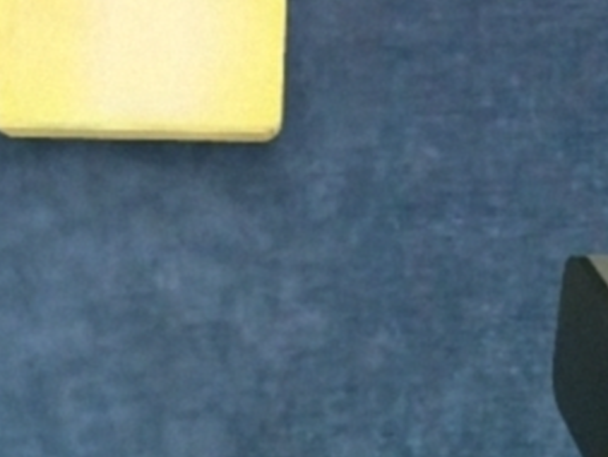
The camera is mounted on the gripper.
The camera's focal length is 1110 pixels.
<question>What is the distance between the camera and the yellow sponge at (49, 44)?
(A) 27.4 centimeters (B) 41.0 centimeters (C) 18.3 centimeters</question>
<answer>(B)</answer>
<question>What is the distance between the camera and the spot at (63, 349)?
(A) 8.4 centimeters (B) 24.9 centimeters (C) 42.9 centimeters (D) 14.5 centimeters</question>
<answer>(C)</answer>
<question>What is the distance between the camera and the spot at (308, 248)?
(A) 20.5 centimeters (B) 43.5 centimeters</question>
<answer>(B)</answer>
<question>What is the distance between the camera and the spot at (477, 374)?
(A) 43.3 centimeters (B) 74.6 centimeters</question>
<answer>(A)</answer>
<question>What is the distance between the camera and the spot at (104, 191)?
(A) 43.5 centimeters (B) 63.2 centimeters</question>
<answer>(A)</answer>
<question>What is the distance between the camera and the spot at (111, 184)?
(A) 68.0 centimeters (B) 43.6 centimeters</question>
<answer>(B)</answer>
